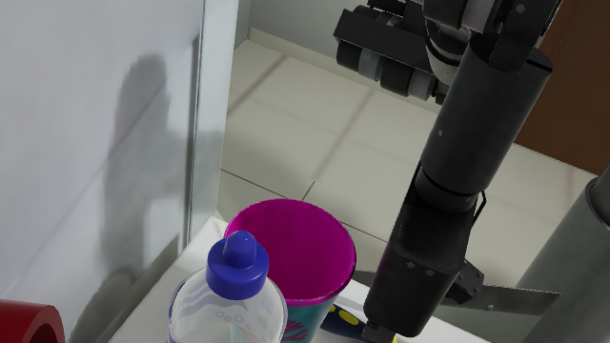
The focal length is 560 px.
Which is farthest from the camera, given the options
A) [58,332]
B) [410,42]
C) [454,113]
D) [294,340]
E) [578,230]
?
[578,230]

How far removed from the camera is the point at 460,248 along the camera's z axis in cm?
34.5

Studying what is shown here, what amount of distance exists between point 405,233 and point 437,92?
0.303m

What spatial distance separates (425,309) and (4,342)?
0.242 m

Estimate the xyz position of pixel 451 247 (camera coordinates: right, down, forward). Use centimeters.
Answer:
(9.0, 4.7, 34.4)

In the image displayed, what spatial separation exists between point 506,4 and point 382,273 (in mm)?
172

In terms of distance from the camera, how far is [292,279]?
475 mm

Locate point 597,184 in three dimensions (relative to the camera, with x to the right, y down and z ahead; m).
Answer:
(0.456, 0.020, 0.874)

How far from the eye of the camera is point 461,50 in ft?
1.288

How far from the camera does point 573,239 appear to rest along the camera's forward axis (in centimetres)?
88.5

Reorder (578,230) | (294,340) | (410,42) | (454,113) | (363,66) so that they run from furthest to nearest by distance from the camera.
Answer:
(578,230)
(363,66)
(410,42)
(294,340)
(454,113)

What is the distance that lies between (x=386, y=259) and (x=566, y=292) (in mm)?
694

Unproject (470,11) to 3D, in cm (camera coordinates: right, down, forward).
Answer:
(8.4, -8.2, 28.6)

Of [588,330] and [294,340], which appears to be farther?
[588,330]

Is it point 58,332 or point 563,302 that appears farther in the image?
point 563,302

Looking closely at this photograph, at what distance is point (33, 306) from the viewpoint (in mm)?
212

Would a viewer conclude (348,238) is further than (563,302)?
No

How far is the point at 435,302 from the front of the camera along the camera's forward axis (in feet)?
1.141

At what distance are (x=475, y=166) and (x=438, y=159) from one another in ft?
0.073

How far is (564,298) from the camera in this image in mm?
916

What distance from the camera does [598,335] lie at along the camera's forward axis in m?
0.929

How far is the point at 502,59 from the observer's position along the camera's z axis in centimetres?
29.6

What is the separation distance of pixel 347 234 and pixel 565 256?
2.072ft
